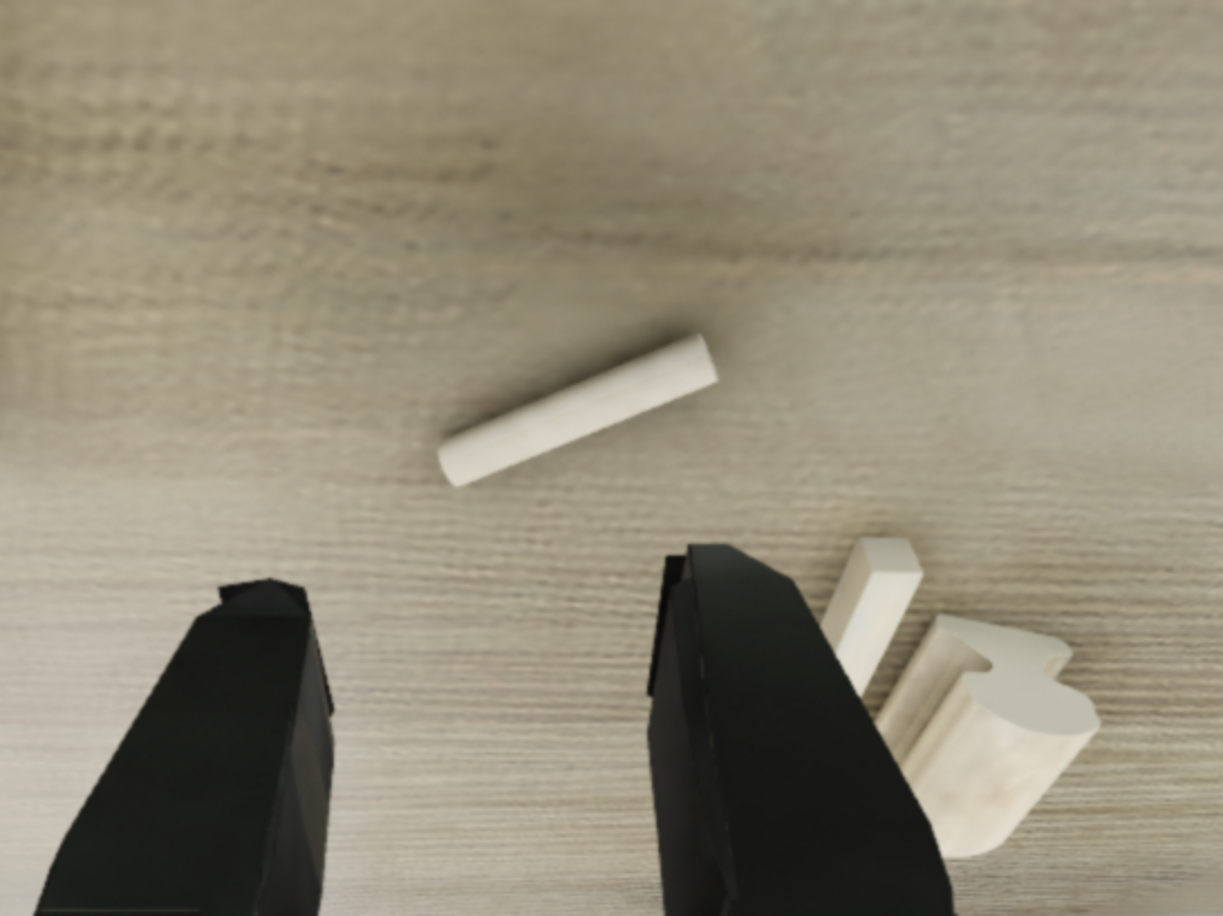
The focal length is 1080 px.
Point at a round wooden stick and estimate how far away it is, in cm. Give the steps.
Location: (666, 363)
Edges: (441, 466), (709, 356)
Size in the image = sqrt((709 - 441)**2 + (466 - 356)**2) = 290 px
Actual size ~ 4.9 cm
Depth = focal length * actual size / size in the image = 1080 * 4.9 / 290 = 18.2 cm
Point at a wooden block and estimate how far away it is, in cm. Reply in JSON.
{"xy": [964, 715], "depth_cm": 21.8}
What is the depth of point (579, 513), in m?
0.21
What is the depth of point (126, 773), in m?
0.09
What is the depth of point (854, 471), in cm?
20.2
